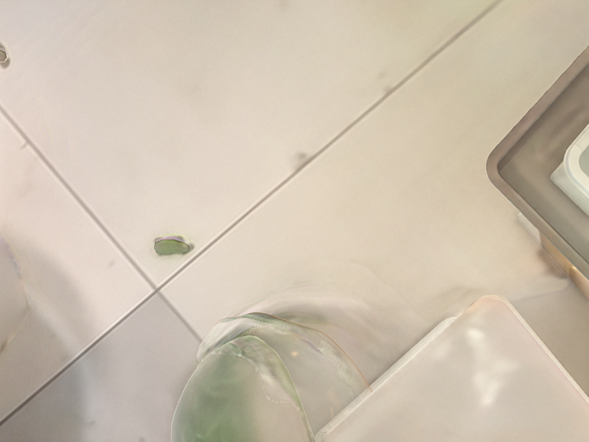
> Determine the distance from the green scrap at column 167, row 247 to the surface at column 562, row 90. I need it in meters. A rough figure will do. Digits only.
0.5
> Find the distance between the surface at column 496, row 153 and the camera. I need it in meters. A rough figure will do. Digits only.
1.7
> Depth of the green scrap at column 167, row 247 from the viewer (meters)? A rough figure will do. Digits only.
1.8
